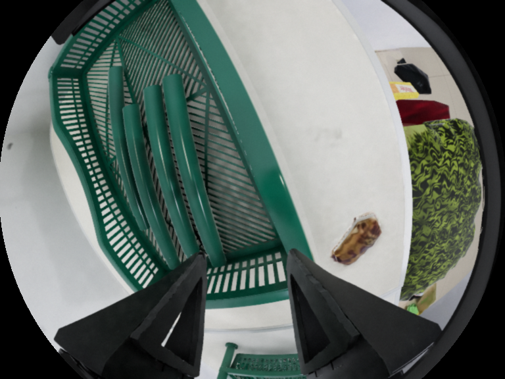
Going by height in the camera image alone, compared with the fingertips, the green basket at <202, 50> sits higher.
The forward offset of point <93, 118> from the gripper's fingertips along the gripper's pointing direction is 13.3 cm.
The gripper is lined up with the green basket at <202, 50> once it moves 3.2 cm to the left and 12.9 cm up.
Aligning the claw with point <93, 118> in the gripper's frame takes 22.6 cm to the left and 10.2 cm up.
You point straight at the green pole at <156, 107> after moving 8.5 cm to the left and 9.0 cm up.
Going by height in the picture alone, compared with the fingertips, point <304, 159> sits higher.
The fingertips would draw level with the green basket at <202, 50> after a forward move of 6.4 cm.
